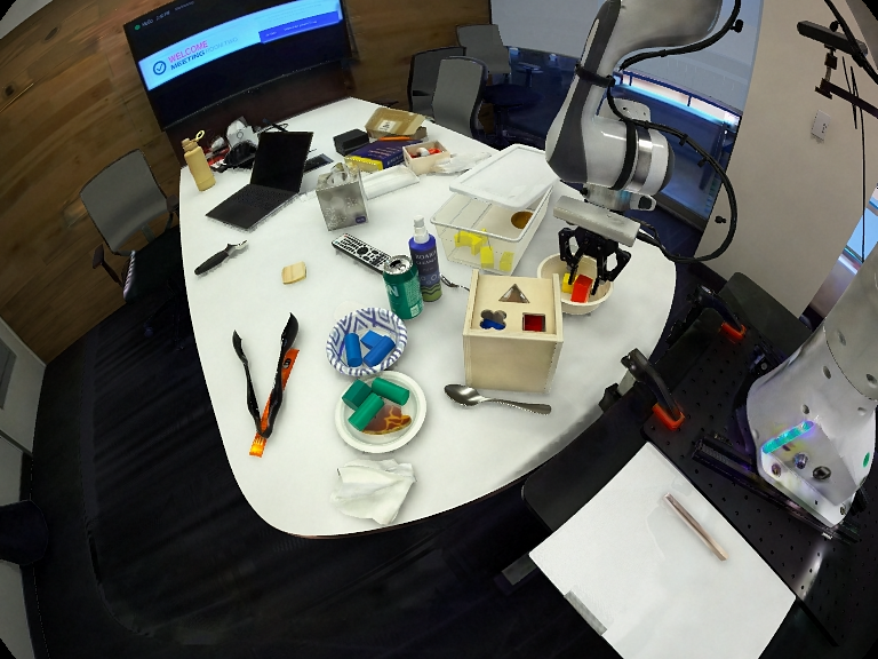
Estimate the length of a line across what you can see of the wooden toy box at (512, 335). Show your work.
Actual size: about 18.5 cm
Opposite edges: (510, 391), (516, 277)
Size in pixels = sqrt((516 - 510)^2 + (391 - 277)^2) = 114 px
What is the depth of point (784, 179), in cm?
103.2
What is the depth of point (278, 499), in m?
0.506
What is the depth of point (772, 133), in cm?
97.7
